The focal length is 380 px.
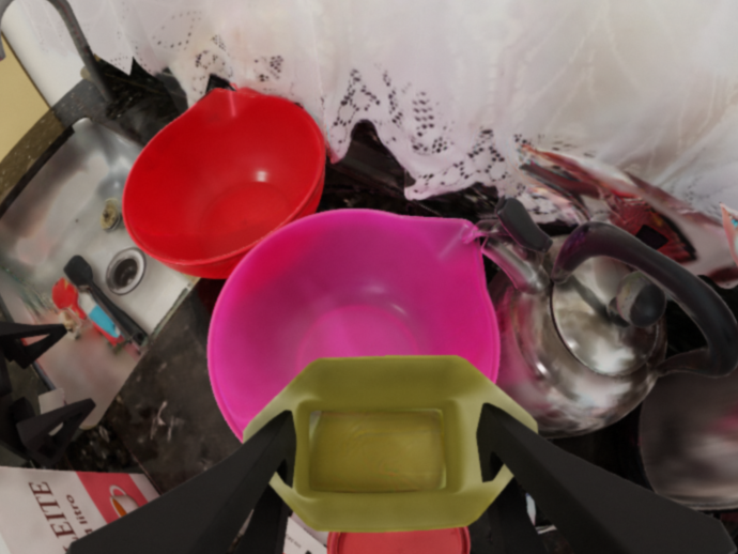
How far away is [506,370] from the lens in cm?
24.9

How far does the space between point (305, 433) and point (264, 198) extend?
316 millimetres

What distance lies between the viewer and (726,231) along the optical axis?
0.231ft

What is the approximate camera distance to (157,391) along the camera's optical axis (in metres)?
0.325

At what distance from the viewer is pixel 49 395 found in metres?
0.313

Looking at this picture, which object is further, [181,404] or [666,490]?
[181,404]

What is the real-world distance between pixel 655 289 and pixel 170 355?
0.407 m

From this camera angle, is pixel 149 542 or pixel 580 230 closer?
pixel 149 542

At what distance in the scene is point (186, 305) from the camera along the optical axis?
0.364 meters

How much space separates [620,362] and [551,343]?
5.2 centimetres

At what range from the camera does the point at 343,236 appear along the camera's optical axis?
12.42 inches

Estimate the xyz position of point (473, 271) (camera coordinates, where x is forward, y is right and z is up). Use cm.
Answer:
(27.5, 7.7, 0.4)

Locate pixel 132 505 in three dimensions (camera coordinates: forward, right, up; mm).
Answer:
(228, -192, -185)

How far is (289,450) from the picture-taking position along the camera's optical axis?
0.099m

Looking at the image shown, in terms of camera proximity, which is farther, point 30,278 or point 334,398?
point 30,278

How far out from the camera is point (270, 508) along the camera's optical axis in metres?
0.086

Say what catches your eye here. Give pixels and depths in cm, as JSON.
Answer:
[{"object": "red utensil", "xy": [70, 301], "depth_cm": 53.0}, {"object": "empty red mixing bowl", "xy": [271, 160], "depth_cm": 41.4}]

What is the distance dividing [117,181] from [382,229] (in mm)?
673
